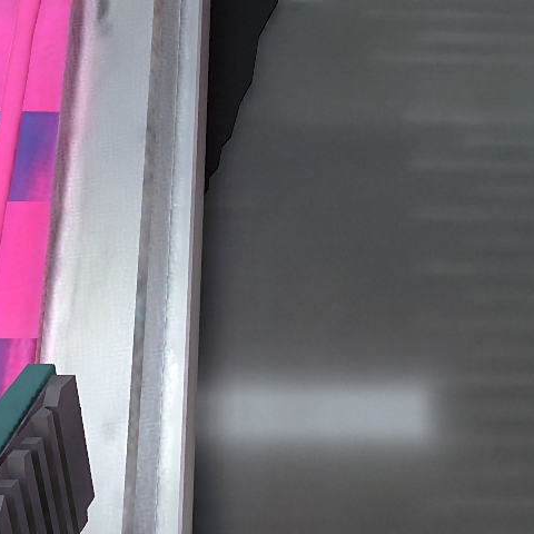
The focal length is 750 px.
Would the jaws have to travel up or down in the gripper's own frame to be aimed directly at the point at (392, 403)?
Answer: In the gripper frame, the vertical direction toward the point at (392, 403) is down.
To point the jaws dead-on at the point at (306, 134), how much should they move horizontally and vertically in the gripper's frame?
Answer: 1.1 cm left and 0.1 cm up, then it's aligned.
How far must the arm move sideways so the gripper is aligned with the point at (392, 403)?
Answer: It comes to 1.8 cm right.
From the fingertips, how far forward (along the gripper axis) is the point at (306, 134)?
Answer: 17.6 cm from the fingertips.
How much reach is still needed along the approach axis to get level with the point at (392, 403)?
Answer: That'd be 11.3 cm.
